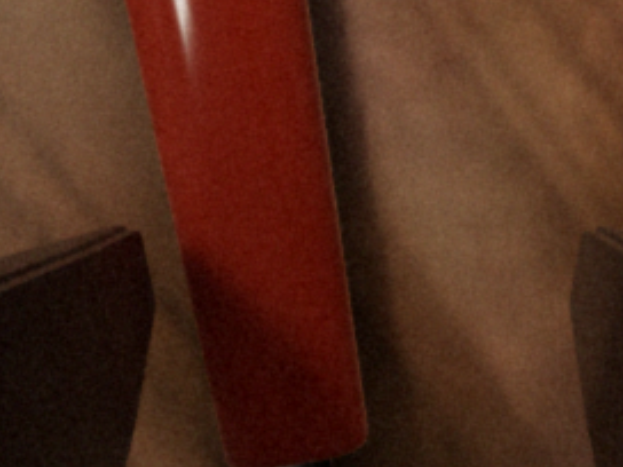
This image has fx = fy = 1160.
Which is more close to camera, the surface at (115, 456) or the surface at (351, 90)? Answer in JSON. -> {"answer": "surface at (115, 456)"}
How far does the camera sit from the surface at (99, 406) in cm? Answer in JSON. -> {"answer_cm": 9.6}
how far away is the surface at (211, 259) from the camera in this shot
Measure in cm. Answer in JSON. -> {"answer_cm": 11.6}
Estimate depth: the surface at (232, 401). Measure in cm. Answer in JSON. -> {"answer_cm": 11.9}
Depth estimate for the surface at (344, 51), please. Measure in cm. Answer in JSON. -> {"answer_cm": 12.6}
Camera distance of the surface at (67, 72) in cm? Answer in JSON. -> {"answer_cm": 12.8}
